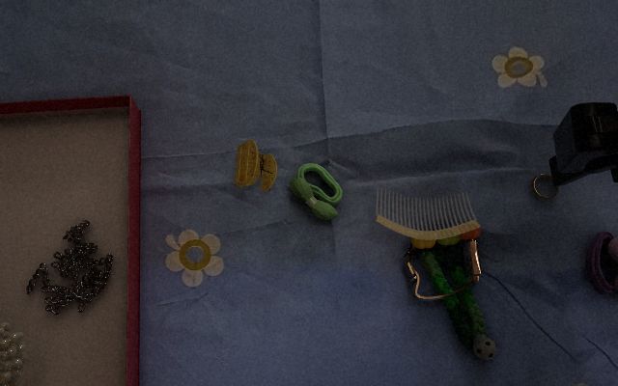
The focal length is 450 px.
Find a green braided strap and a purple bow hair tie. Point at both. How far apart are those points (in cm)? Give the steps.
Green braided strap: pixel (479, 334), depth ≈ 35.3 cm
Purple bow hair tie: pixel (599, 237), depth ≈ 37.3 cm
Offset across the image ≈ 13.0 cm
Depth offset = 37.3 − 35.3 = 2.0 cm
Straight-line distance = √(offset across the image² + depth offset²) = √(13.0² + 2.0²) = 13.2 cm
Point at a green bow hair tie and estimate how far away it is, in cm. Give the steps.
Pixel: (307, 190)
Opposite edges: (298, 169), (333, 205)
Span in pixels = √((333 − 298)² + (205 − 169)²) = 50 px
Real span ≈ 4.3 cm
Distance = focal length × real span ÷ span in pixels = 450 × 4.3 ÷ 50 = 38.7 cm
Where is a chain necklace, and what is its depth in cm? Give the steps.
Pixel: (76, 291)
Opposite edges: (53, 254), (100, 292)
Span in pixels = √((100 − 53)² + (292 − 254)²) = 60 px
Real span ≈ 4.7 cm
Distance = focal length × real span ÷ span in pixels = 450 × 4.7 ÷ 60 = 35.2 cm
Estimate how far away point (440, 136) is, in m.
0.404
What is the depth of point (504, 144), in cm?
40.8
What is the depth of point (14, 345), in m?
0.252
